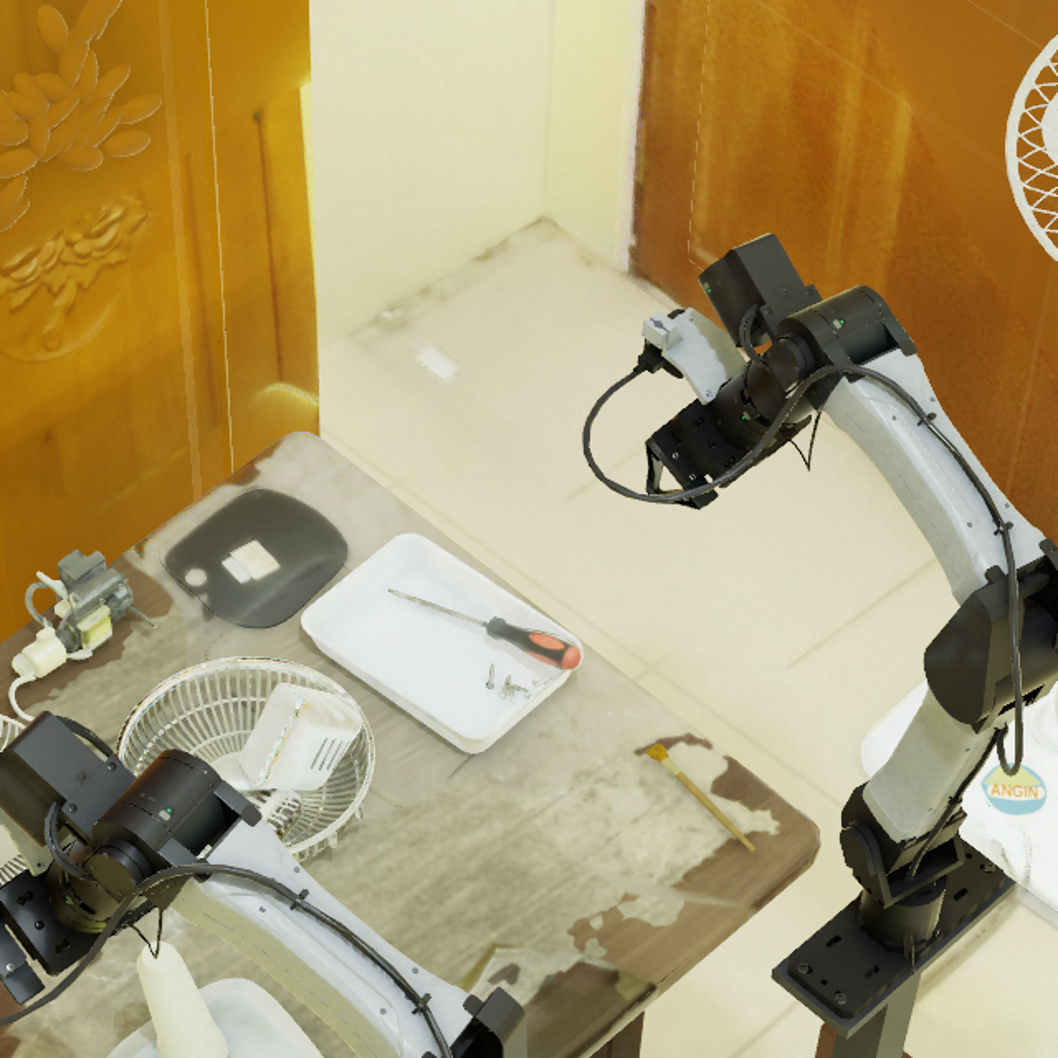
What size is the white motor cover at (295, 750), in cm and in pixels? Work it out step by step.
Actual size ≈ 8.9 cm
Edges: (276, 788), (325, 693)
Size in pixels = √((325 - 276)² + (788 - 693)²) = 107 px
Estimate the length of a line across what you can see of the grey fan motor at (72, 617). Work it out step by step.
Actual size ≈ 7.4 cm
Edges: (56, 580), (89, 656)
Size in pixels = √((89 - 56)² + (656 - 580)²) = 83 px
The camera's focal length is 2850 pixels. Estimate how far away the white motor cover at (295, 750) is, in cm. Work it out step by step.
Distance from the camera = focal length × actual size / size in pixels = 2850 × 8.9 / 107 = 237.1 cm
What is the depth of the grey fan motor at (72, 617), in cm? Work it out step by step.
Distance from the camera = focal length × actual size / size in pixels = 2850 × 7.4 / 83 = 254.1 cm
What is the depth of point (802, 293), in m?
2.059
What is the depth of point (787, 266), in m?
2.062
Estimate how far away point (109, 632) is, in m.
2.479
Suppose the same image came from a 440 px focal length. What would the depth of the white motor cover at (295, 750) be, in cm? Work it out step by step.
Distance from the camera = focal length × actual size / size in pixels = 440 × 8.9 / 107 = 36.6 cm
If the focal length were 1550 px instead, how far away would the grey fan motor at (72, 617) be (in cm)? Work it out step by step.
Distance from the camera = focal length × actual size / size in pixels = 1550 × 7.4 / 83 = 138.2 cm
